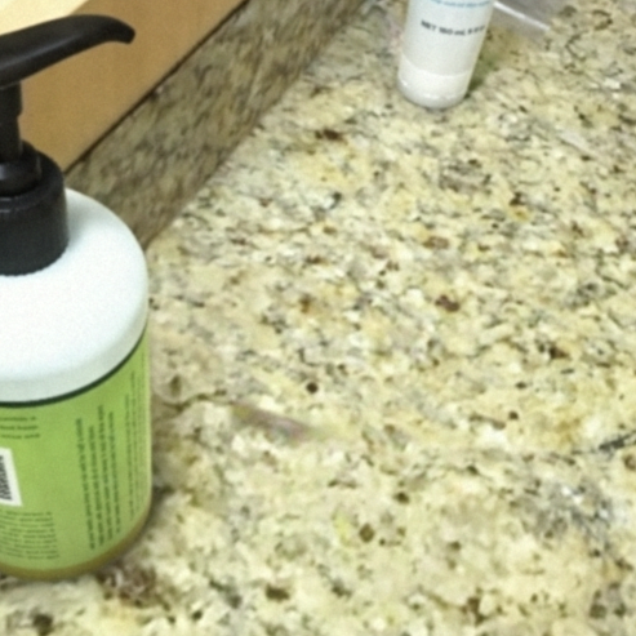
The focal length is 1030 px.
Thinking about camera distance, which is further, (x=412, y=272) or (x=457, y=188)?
(x=457, y=188)

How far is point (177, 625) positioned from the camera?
33.0 centimetres

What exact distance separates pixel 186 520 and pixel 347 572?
0.193 ft

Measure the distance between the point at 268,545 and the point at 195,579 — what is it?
0.03 meters

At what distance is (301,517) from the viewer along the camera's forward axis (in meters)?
0.36

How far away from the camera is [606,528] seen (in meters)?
0.37

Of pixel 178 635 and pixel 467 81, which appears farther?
pixel 467 81

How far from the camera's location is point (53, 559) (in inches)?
12.68

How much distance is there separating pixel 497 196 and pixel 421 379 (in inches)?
4.79

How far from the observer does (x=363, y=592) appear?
1.134ft

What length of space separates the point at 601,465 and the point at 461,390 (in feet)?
0.20

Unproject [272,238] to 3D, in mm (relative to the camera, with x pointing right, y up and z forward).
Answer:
(-20, 35, 453)

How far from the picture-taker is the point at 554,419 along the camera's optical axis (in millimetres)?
405

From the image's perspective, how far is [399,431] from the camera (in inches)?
15.43

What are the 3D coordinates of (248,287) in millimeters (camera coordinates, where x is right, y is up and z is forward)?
(-29, 13, 432)

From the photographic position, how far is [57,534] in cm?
31.1

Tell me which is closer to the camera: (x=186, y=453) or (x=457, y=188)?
(x=186, y=453)

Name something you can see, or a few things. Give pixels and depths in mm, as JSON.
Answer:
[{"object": "green soap pump bottle", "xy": [35, 376], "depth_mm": 251}]
